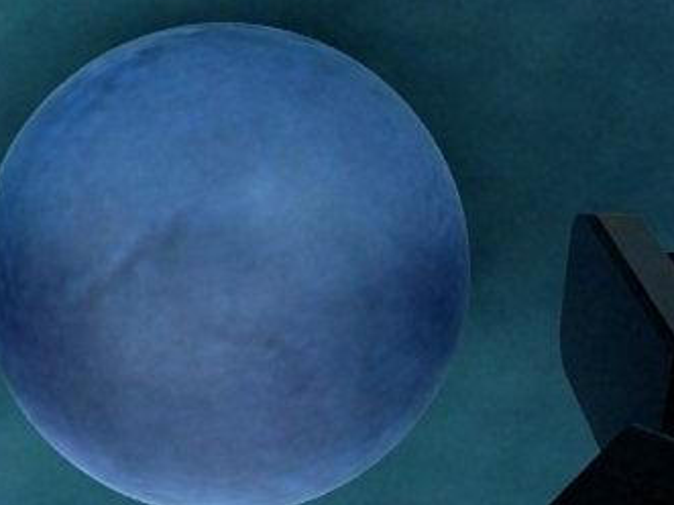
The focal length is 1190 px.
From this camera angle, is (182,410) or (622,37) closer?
(182,410)

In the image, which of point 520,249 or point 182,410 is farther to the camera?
point 520,249

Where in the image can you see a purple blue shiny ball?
(149, 312)

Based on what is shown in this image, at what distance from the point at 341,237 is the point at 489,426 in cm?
8.8

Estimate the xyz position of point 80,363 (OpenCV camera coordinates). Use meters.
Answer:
(-0.028, 0.012, 0.128)

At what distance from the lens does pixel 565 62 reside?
0.178 m

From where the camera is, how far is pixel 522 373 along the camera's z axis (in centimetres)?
20.1

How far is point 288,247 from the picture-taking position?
0.125 metres

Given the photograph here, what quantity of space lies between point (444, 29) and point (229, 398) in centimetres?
7.3

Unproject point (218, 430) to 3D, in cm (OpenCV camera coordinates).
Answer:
(-1.3, 1.9, 12.9)

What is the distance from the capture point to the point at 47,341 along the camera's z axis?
0.130 metres

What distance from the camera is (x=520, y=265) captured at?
192mm

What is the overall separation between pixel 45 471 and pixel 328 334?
0.312ft

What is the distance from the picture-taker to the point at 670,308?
0.125m

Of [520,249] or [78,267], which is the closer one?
[78,267]

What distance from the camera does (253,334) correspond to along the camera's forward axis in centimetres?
12.5

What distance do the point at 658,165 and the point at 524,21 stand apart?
0.105 ft

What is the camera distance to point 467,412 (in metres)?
0.204
